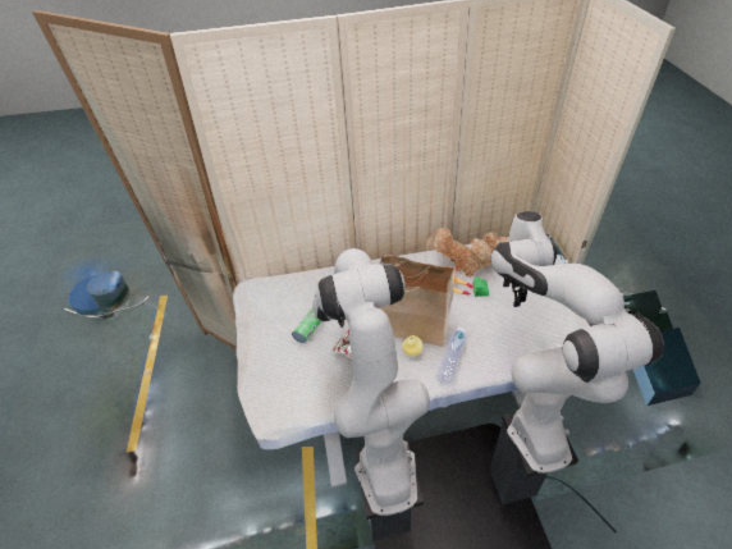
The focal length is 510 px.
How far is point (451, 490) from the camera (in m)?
2.09
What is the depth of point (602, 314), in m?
1.11
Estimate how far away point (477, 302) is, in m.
2.06
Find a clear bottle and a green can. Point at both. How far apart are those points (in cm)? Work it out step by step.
Clear bottle: pixel (457, 337), depth ≈ 187.1 cm
Green can: pixel (306, 328), depth ≈ 189.0 cm
Gap across the image ≈ 56.0 cm
Depth gap = 189.0 - 187.1 = 1.9 cm
Distance = √(gap across the image² + depth gap²) = √(56.0² + 1.9²) = 56.0 cm
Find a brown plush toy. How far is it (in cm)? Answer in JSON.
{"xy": [458, 255], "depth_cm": 211.2}
